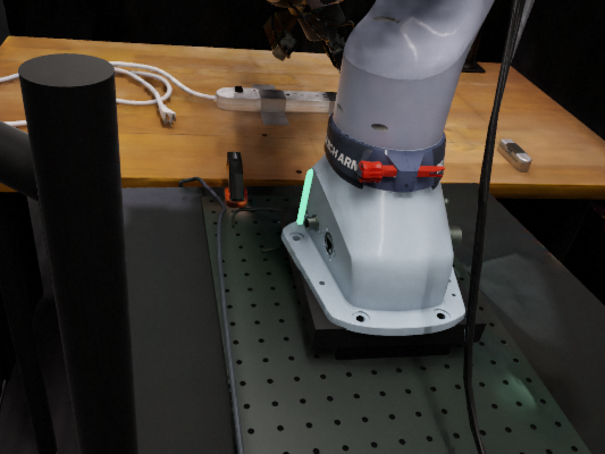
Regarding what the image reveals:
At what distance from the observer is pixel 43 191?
0.707ft

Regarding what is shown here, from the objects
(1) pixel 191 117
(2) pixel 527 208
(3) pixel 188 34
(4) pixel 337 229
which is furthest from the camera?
(2) pixel 527 208

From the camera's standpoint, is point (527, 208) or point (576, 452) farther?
point (527, 208)

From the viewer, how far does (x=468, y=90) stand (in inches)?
51.68

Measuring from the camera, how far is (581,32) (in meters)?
1.268

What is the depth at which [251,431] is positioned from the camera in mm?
492

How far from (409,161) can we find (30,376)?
3.004 feet

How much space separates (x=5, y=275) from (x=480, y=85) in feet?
3.494

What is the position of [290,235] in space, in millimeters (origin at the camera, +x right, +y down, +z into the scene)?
(-14, 9, 640)

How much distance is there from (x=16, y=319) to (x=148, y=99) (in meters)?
0.464

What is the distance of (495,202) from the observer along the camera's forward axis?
2.896 ft

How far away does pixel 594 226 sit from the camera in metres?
1.251

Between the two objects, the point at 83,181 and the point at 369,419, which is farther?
the point at 369,419

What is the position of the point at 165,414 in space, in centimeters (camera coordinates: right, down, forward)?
(-12.0, 16.4, 50.6)

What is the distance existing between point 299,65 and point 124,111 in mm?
459

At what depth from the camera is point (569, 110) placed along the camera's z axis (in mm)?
1326

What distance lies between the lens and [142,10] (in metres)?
1.316

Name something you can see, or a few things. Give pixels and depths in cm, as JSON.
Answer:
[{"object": "white power strip", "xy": [225, 102], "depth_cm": 106.3}]
